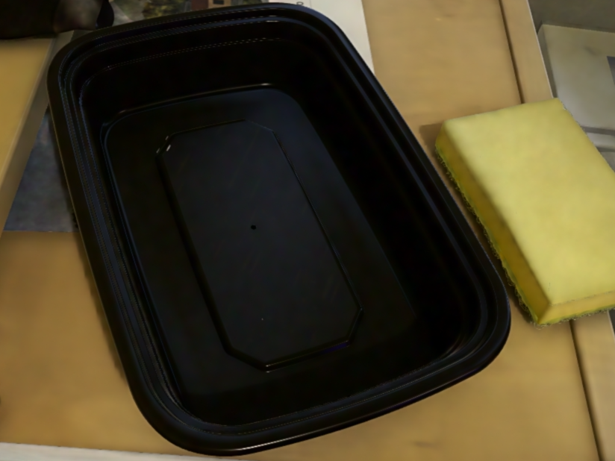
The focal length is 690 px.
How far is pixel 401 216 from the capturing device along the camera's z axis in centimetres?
32.0

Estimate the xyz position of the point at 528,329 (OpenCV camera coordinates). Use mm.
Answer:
(100, 45, 318)

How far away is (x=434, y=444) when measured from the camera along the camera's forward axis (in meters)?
0.281

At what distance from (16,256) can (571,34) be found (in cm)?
50.1

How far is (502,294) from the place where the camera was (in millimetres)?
275

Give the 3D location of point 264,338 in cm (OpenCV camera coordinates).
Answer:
(-1.8, 4.6, 29.3)

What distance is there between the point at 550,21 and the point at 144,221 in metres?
0.451

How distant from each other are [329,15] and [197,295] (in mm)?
219

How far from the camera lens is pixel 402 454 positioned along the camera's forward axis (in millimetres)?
277

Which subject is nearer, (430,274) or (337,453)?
(337,453)

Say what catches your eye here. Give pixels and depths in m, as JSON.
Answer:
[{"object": "yellow sponge", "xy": [534, 213], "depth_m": 0.327}, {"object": "black plastic tray", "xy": [266, 149], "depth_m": 0.355}]

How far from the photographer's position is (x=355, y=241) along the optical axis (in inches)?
13.06

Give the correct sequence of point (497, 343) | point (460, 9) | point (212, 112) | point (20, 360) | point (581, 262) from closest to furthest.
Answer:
1. point (497, 343)
2. point (20, 360)
3. point (581, 262)
4. point (212, 112)
5. point (460, 9)

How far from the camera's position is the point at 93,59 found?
0.332 metres

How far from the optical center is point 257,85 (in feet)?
1.260

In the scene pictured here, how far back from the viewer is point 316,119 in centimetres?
37.3

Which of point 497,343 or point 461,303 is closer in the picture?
point 497,343

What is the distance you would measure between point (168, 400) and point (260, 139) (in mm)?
164
